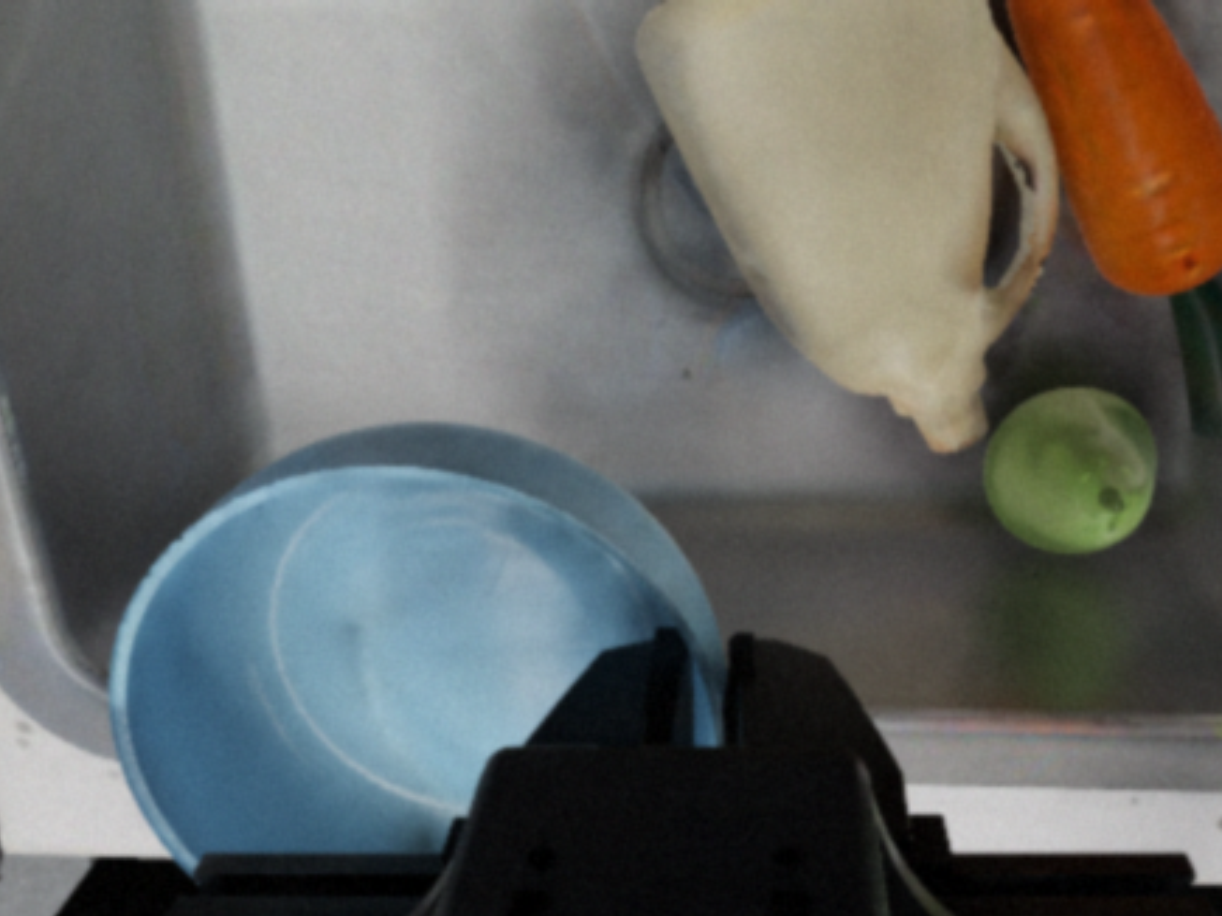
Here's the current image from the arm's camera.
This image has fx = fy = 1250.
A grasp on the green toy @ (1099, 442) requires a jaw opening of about 1.3 inches.
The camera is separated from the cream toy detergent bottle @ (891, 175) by 8.5 inches.
